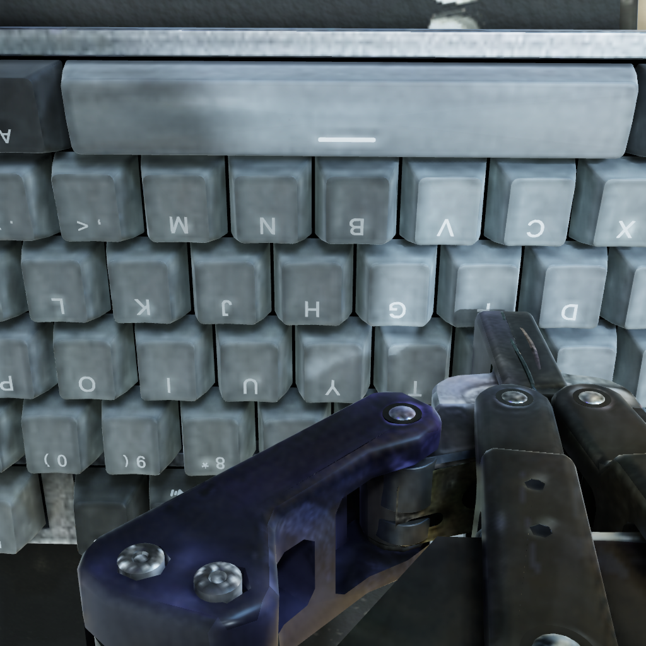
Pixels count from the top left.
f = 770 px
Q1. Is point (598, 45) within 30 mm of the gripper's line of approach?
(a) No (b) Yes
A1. (a) No

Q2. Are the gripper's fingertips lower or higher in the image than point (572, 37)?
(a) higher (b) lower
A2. (b) lower

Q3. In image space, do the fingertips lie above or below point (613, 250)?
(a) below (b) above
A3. (a) below

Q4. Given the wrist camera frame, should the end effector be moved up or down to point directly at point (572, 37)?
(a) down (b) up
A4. (b) up

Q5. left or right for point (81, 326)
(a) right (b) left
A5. (b) left

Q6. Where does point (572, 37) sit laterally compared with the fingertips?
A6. 12 mm right

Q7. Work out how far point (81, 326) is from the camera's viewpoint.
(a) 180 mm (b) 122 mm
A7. (a) 180 mm

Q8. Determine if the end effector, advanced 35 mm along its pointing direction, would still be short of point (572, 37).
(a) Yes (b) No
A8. (b) No

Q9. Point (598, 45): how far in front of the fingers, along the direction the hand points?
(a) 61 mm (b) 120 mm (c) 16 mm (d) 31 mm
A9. (c) 16 mm

